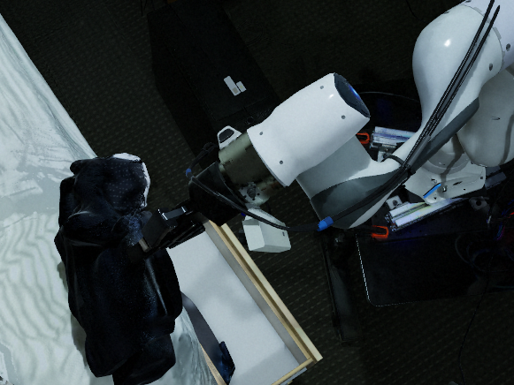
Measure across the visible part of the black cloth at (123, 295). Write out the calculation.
True span ≈ 35.8 cm
Opposite edges: (85, 159), (148, 383)
Span in the image = √((148 - 85)² + (383 - 159)²) = 233 px
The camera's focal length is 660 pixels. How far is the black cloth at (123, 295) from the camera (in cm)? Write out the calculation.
Distance = focal length · true span / span in the image = 660 · 35.8 / 233 = 101.4 cm
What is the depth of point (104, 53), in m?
2.682
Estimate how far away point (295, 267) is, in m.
2.390
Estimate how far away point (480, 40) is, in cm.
85.0
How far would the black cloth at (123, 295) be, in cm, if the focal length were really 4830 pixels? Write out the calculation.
Distance = focal length · true span / span in the image = 4830 · 35.8 / 233 = 742.1 cm
